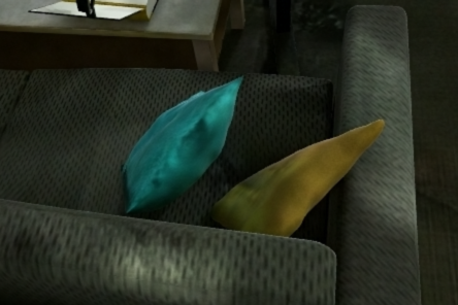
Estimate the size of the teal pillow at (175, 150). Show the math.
Physical span ≈ 28.4 cm
Opposite edges: (125, 211), (235, 79)
Apparent span = √((235 − 125)² + (211 − 79)²) = 172 px
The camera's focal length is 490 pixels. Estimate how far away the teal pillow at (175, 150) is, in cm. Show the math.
Distance from the camera = focal length × physical span ÷ apparent span = 490 × 28.4 ÷ 172 = 80.9 cm
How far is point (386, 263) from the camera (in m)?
0.702
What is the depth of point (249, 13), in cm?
192.5
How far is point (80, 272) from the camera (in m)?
0.627
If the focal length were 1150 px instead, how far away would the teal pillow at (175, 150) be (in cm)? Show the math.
Distance from the camera = focal length × physical span ÷ apparent span = 1150 × 28.4 ÷ 172 = 189.9 cm
